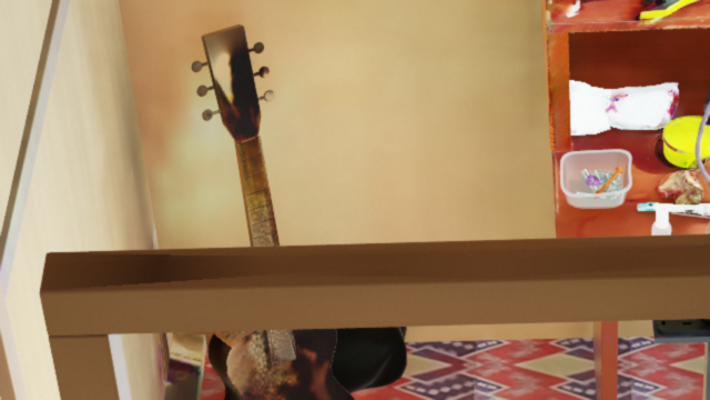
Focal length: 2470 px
The clear plastic container at (570, 167) to the tissue pack at (655, 106), how far? 0.2 m
The white brush at (700, 208) to the point at (208, 265), how far? 1.9 m
The point at (291, 177) to the yellow round container at (675, 157), how far? 0.9 m
The point at (252, 192) to the point at (331, 261), how far? 2.3 m
The point at (79, 321) to the point at (453, 49), how far? 2.4 m
In this picture, how far from the camera is the point at (353, 100)? 4.6 m
What is the depth value of the tissue pack at (655, 106)? 4.2 m
Distance from camera to the yellow round container at (675, 157): does it exceed 8.4 m? Nope
